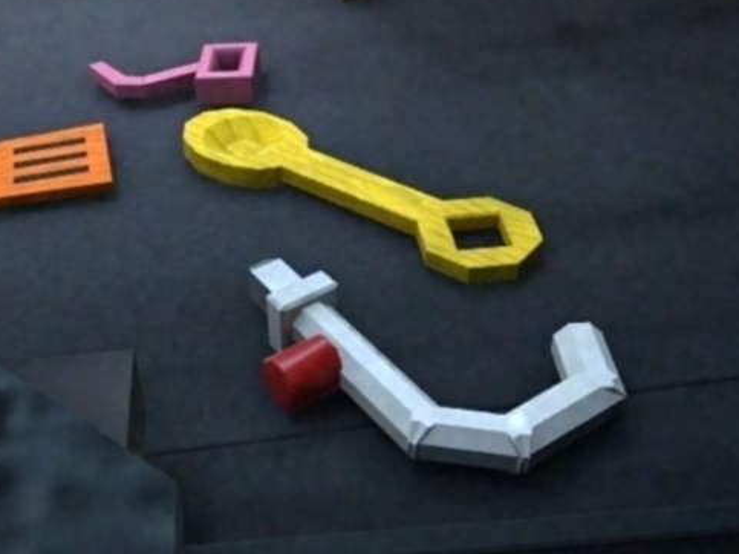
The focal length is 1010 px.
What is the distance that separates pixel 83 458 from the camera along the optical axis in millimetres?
183

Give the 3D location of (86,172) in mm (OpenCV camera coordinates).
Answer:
(-94, -35, 329)

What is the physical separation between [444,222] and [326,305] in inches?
2.25

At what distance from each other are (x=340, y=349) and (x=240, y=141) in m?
0.126

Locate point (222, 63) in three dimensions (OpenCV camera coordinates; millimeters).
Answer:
(-58, -84, 392)

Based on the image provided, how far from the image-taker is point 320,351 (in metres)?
0.243

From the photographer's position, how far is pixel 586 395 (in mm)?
235

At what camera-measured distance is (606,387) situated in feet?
0.778

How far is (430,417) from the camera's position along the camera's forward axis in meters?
0.228

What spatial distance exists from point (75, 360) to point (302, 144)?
143mm

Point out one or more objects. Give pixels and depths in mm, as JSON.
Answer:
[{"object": "tap", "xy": [586, 383], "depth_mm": 238}, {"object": "hook", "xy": [224, 66], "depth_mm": 393}, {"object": "spoon", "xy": [224, 146], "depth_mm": 344}, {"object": "turner", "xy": [48, 161], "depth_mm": 335}]

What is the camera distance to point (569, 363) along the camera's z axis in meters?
0.246

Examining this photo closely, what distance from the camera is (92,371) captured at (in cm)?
21.1

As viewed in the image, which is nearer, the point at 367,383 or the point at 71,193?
the point at 367,383

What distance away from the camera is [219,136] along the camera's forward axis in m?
0.345

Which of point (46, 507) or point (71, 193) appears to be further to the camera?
point (71, 193)

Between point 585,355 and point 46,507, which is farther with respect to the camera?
point 585,355
